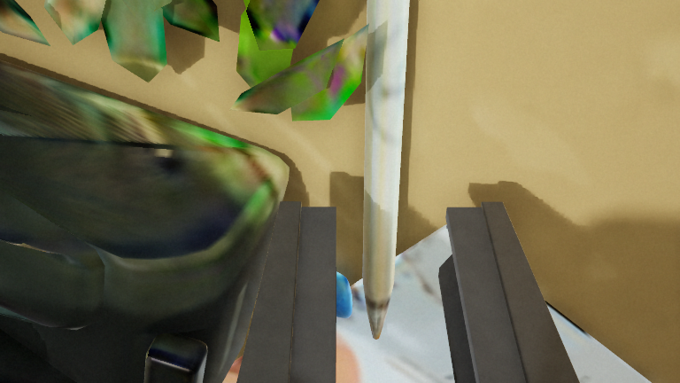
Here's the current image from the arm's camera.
the green leaf cuttings @ (262, 19) z distance from camera = 12.8 centimetres.
depth of the white writing utensil @ (382, 38) = 13.7 centimetres.
camera-nearest of pixel (4, 138) and pixel (284, 341) = Pixel (284, 341).
nearer item, pixel (521, 380) vs pixel (109, 342) = Pixel (521, 380).
pixel (233, 271) camera range = 15.1 centimetres.
distance from camera to pixel (83, 113) = 16.2 centimetres.
distance from camera to pixel (122, 208) = 14.4 centimetres.
